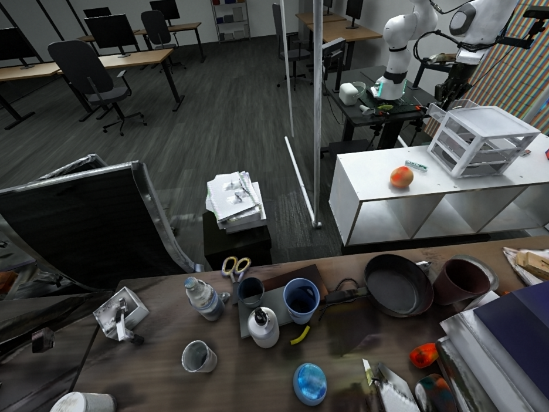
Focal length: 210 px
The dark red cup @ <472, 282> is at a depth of 548mm.
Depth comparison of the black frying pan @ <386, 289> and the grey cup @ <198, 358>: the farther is the black frying pan.
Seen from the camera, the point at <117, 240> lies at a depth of 701mm.
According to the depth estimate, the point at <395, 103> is 1389mm from the camera.
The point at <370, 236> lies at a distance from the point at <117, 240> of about 1035mm.
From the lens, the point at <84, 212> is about 627mm away.
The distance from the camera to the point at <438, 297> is 583mm.
